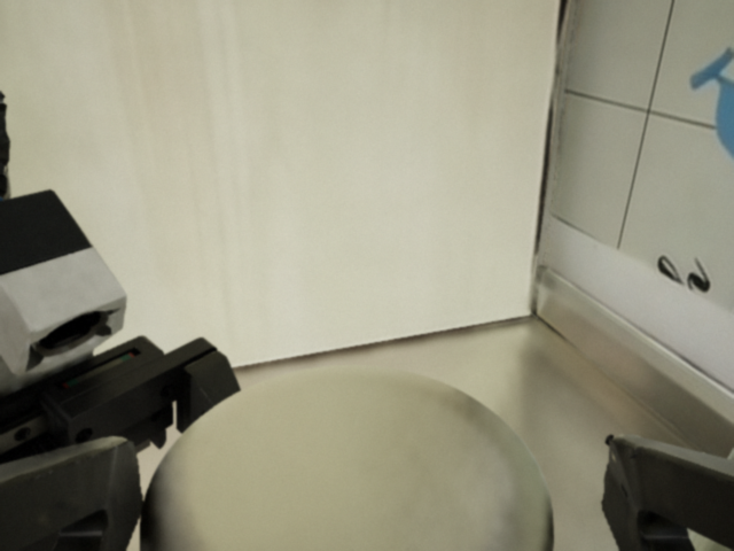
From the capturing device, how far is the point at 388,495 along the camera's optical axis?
0.088 m

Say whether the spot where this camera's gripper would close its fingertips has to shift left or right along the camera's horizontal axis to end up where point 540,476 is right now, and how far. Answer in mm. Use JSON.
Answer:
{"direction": "right", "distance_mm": 27}

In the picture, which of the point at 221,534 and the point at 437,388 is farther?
the point at 437,388

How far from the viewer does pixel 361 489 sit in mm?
89

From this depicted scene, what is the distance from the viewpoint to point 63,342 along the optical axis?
182mm

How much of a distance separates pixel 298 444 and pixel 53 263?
0.370 feet

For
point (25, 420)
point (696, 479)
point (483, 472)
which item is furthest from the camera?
point (25, 420)

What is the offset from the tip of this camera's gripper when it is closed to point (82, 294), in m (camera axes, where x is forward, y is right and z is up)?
(0.070, -0.084, 0.027)

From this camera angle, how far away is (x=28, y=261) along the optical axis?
16.7 centimetres

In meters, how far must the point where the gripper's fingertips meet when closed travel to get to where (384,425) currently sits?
0.008

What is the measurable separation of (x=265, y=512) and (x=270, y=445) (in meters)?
0.014

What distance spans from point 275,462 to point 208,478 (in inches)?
0.42

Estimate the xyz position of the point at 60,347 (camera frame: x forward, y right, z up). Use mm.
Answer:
(181, -95, -22)

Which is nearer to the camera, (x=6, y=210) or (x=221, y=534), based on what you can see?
(x=221, y=534)

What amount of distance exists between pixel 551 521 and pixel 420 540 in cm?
2.1

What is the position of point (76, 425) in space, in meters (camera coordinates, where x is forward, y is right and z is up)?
(0.215, -0.107, -0.055)

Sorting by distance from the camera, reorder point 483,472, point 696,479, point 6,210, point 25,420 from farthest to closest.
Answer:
point 25,420
point 6,210
point 483,472
point 696,479

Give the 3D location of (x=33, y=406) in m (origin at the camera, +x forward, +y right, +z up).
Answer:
(0.222, -0.127, -0.050)

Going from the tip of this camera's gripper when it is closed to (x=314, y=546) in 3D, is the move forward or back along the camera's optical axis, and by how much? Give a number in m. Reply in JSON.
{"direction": "back", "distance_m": 0.020}

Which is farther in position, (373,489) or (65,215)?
(65,215)

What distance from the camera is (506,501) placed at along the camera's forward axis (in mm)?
87

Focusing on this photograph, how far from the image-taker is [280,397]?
109 millimetres

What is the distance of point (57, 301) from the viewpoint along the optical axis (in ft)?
0.540

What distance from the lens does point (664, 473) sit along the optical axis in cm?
7.9

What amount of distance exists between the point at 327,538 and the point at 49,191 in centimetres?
15.3

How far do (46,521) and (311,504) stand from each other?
3.5 centimetres

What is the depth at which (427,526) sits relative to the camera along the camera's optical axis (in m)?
0.083
